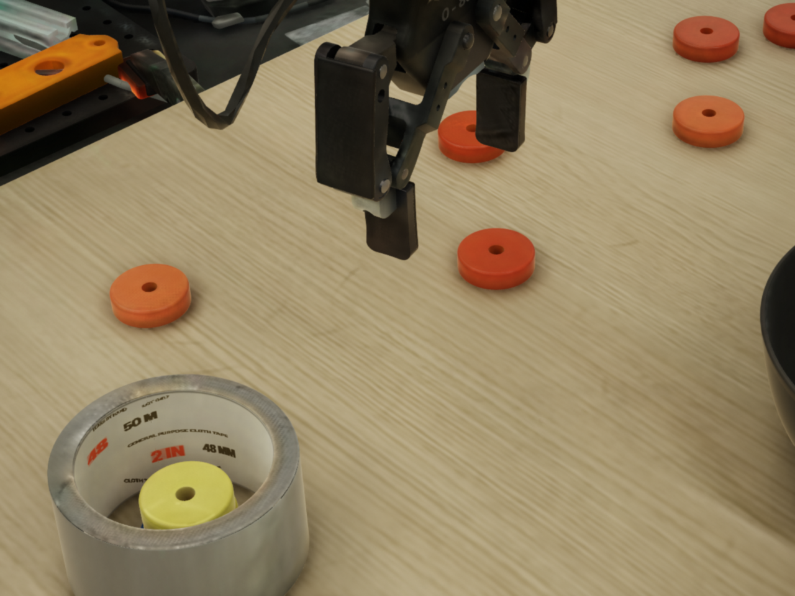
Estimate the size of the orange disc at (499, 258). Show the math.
Actual size ≈ 3.7 cm
Edge pixels: (457, 258), (535, 258)
Size in the image = 535 − 457 = 78 px
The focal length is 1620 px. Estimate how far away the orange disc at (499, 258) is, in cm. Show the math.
Distance from the camera = focal length × actual size ÷ size in the image = 1620 × 3.7 ÷ 78 = 76.8 cm
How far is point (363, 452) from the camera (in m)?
0.676
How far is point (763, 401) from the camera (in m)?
0.690
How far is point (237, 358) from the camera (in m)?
0.726
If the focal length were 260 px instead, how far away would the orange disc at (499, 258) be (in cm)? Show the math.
Distance from the camera = focal length × actual size ÷ size in the image = 260 × 3.7 ÷ 78 = 12.3 cm
